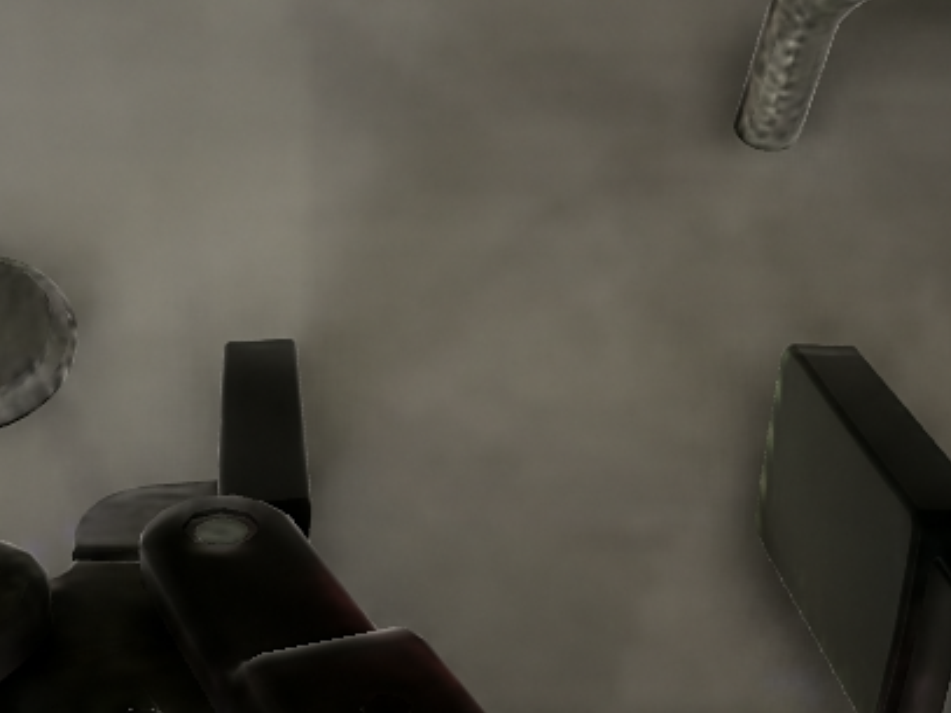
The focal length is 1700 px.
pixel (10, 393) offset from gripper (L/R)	Left by 0.054 m
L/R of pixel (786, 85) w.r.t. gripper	Right
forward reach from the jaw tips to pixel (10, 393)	0.011 m
